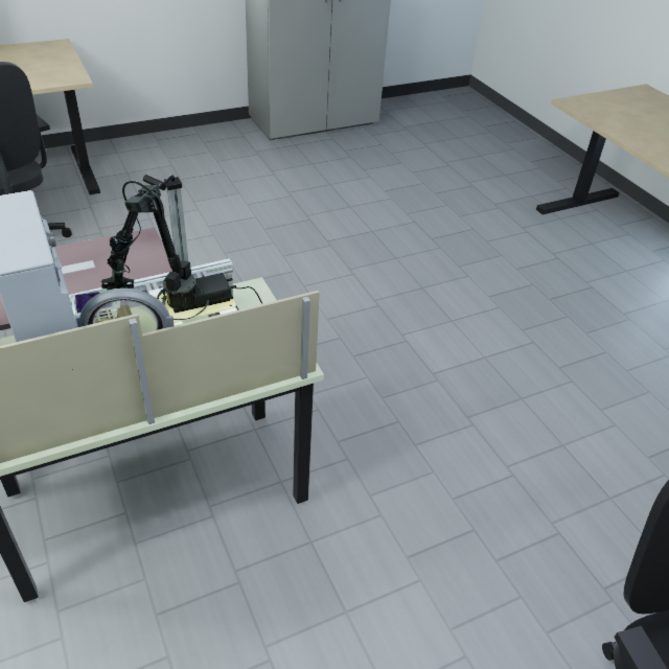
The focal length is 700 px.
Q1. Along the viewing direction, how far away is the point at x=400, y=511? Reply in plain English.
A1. That's 9.2 ft.

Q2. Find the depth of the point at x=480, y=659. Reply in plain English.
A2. 7.8 ft or so.

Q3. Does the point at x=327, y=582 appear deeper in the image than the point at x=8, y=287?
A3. yep

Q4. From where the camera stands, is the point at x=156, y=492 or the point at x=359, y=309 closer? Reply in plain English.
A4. The closer one is the point at x=156, y=492.

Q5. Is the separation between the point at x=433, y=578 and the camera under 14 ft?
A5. yep

